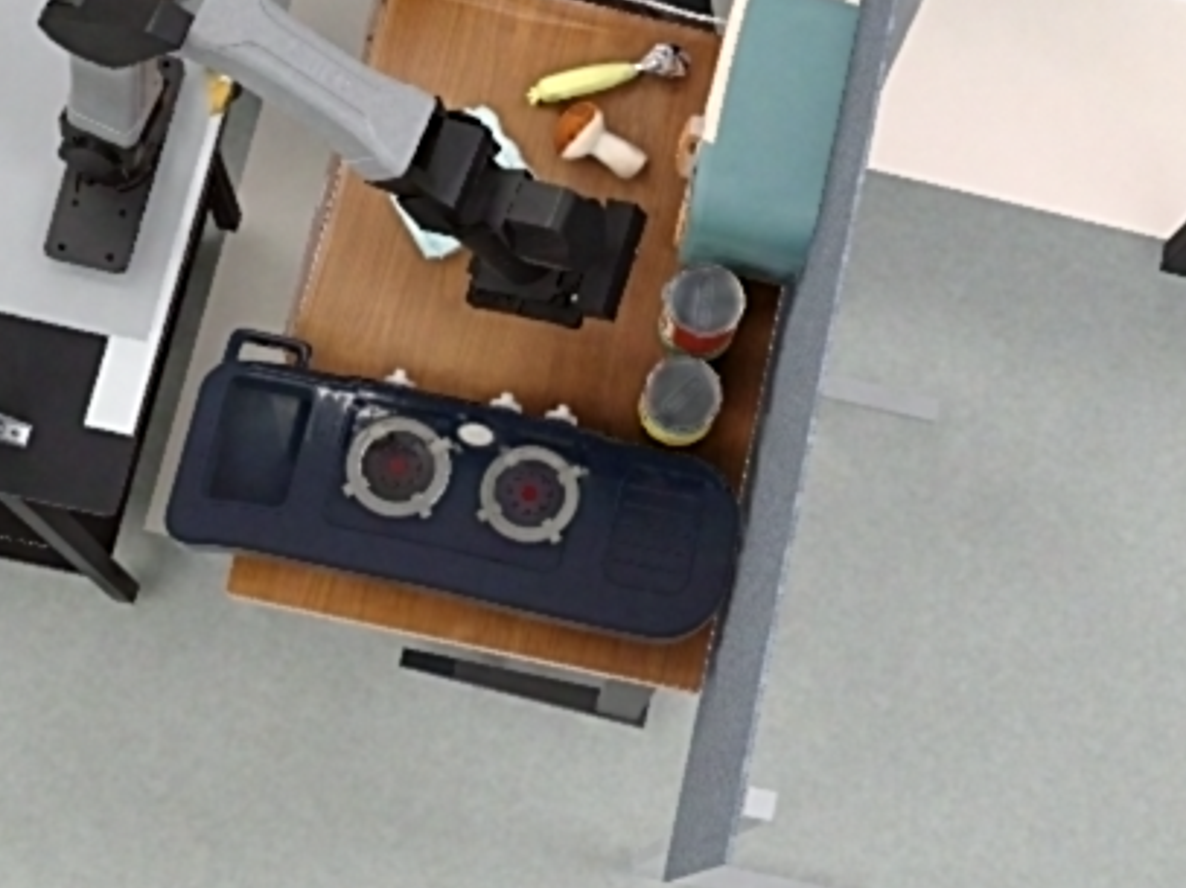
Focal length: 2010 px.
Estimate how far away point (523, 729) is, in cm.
234.7
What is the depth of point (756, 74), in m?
1.67
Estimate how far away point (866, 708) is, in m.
2.41
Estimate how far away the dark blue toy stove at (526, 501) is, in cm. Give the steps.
Actual size ≈ 46.0 cm
Edges: (186, 433), (736, 544)
Size in the image = √((736 − 186)² + (544 − 433)²) = 561 px
Depth = focal length × actual size / size in the image = 2010 × 46.0 / 561 = 164.8 cm
